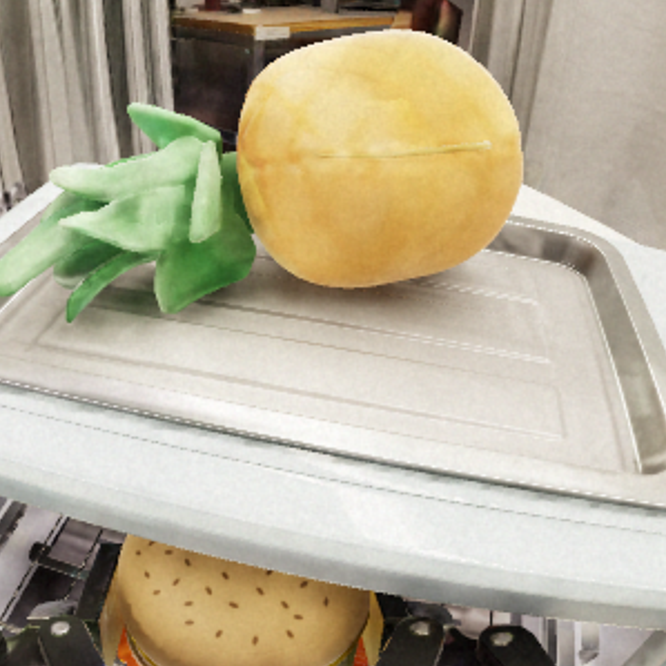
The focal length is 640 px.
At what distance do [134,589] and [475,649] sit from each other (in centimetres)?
8.4

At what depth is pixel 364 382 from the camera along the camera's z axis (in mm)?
175

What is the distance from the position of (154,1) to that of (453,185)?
6.201 ft

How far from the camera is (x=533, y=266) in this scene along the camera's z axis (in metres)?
0.244

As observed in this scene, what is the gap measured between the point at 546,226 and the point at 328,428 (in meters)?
0.154

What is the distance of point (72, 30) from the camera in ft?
5.259

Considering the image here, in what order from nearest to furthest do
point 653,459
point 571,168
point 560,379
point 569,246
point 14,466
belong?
point 14,466 < point 653,459 < point 560,379 < point 569,246 < point 571,168

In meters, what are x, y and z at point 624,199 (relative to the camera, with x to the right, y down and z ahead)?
(0.530, -0.242, 1.055)

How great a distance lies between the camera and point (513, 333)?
202 millimetres

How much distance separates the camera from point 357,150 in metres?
0.162

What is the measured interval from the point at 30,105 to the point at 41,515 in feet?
5.819

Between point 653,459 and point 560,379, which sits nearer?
point 653,459

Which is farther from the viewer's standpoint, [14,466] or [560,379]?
[560,379]

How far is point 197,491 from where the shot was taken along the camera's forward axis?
129 mm

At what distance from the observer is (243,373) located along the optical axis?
0.173 m

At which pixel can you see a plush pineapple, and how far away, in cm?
(422, 168), 16.7 cm

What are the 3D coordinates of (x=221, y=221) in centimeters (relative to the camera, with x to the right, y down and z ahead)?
(-3.3, -3.4, 18.9)

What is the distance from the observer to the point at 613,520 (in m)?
0.131
